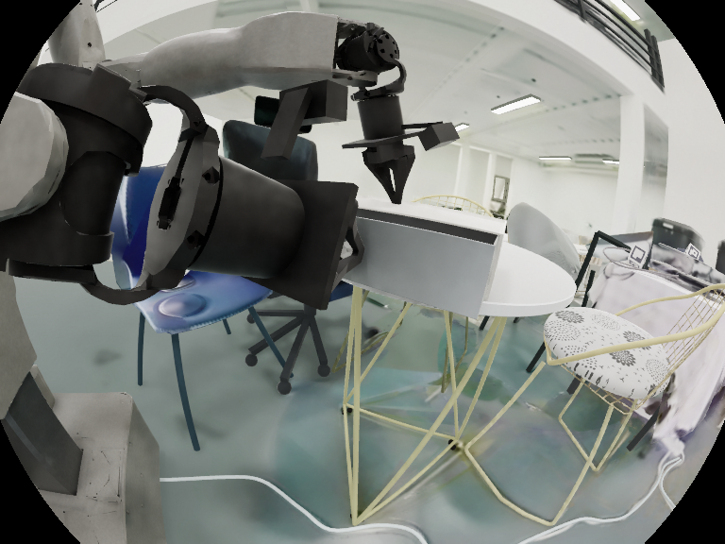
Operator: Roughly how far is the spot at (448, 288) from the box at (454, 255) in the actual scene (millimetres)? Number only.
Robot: 27
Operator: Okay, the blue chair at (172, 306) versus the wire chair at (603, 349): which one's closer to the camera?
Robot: wire chair
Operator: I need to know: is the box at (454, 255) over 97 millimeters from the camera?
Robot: yep
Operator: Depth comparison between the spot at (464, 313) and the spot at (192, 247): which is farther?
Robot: spot at (464, 313)
